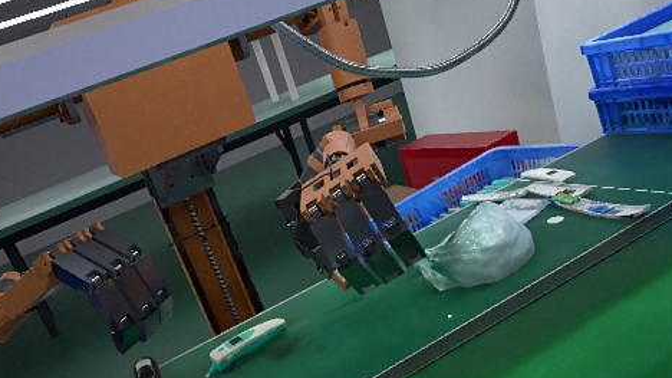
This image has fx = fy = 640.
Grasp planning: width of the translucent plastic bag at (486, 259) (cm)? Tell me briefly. It's about 9.8 centimeters across.
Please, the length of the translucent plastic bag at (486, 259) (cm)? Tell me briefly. around 16.3 centimeters
